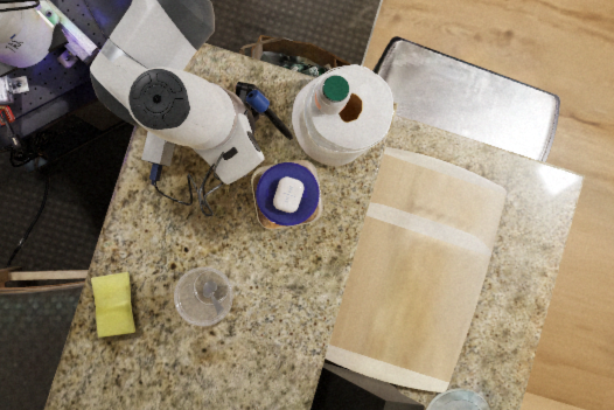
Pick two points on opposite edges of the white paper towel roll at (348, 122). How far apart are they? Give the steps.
Actual size ~ 14.4 cm
Endpoints: (318, 77), (367, 150)
Size in the image = sqrt((367 - 318)**2 + (150 - 77)**2) = 88 px
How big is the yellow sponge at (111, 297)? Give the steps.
Actual size ~ 11.7 cm
Endpoints: (109, 274), (116, 335)
Size in the image = sqrt((116 - 109)**2 + (335 - 274)**2) = 61 px
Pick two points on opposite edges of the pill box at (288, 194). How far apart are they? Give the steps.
Actual size ~ 6.0 cm
Endpoints: (283, 211), (294, 178)
Size in the image = sqrt((294 - 283)**2 + (211 - 178)**2) = 35 px
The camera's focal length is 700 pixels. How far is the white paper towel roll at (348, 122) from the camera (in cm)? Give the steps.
Distance = focal length * actual size / size in the image = 700 * 14.4 / 88 = 114.5 cm
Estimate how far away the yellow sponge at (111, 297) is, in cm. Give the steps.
Distance = focal length * actual size / size in the image = 700 * 11.7 / 61 = 134.3 cm
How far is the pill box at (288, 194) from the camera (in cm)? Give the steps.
Distance = focal length * actual size / size in the image = 700 * 6.0 / 35 = 120.0 cm
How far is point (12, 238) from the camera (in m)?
2.277
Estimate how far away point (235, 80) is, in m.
1.411
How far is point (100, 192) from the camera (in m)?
2.307
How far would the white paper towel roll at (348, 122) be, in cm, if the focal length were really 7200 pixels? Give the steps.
Distance = focal length * actual size / size in the image = 7200 * 14.4 / 88 = 1178.2 cm
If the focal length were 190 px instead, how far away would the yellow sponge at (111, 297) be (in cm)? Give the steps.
Distance = focal length * actual size / size in the image = 190 * 11.7 / 61 = 36.4 cm
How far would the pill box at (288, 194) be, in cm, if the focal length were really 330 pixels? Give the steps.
Distance = focal length * actual size / size in the image = 330 * 6.0 / 35 = 56.6 cm
